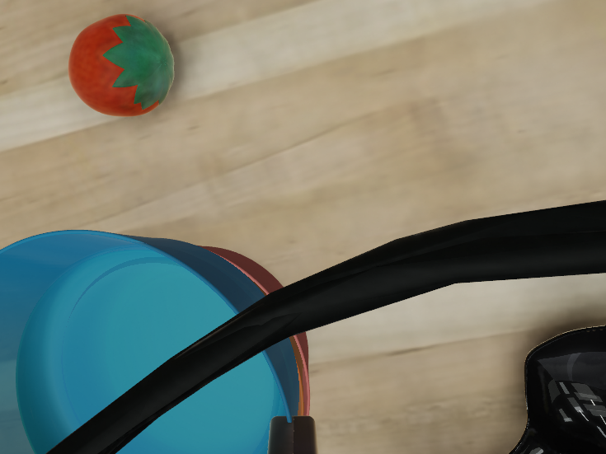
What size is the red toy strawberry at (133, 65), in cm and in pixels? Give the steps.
Actual size: about 4.4 cm
Edges: (68, 65), (173, 65)
Apparent size = 173 - 68 = 105 px
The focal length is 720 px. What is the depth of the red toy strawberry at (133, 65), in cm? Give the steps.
Distance = focal length * actual size / apparent size = 720 * 4.4 / 105 = 30.2 cm
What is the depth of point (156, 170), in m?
0.342
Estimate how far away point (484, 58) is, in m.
0.299
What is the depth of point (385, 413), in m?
0.326
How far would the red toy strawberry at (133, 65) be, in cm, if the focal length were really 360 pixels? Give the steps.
Distance = focal length * actual size / apparent size = 360 * 4.4 / 105 = 15.1 cm
